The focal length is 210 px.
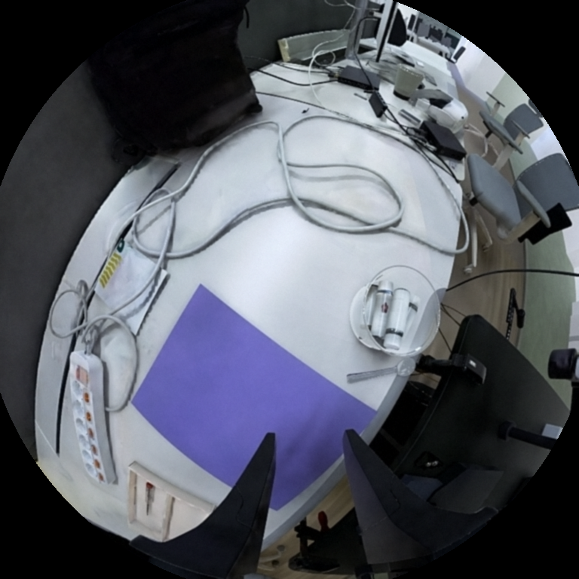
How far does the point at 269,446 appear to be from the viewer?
0.242ft

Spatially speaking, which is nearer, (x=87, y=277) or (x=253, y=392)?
(x=253, y=392)

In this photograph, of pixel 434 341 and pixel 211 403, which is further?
pixel 434 341

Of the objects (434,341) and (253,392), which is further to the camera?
(434,341)

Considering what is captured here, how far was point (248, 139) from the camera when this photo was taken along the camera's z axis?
14.66 inches

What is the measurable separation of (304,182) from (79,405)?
0.625 meters

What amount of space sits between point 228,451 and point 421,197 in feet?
1.904

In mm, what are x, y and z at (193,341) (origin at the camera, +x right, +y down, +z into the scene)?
(-141, 76, 283)

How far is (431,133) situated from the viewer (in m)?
0.359

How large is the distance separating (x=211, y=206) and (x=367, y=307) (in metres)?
0.303

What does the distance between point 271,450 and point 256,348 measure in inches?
8.64

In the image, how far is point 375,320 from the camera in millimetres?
256

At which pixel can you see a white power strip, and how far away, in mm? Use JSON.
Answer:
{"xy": [90, 390], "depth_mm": 219}

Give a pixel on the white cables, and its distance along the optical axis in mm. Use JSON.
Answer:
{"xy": [293, 196], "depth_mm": 309}

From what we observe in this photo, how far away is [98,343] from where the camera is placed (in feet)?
0.923

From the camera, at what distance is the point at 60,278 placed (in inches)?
12.26

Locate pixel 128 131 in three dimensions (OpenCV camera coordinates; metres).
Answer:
(-0.352, -0.346, 0.273)

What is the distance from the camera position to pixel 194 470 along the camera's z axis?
0.789 feet

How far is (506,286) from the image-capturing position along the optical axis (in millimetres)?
1060

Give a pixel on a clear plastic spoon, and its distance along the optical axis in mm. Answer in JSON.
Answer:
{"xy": [408, 363], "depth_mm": 282}

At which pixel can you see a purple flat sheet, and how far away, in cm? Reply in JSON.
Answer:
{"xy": [249, 375], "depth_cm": 27.9}
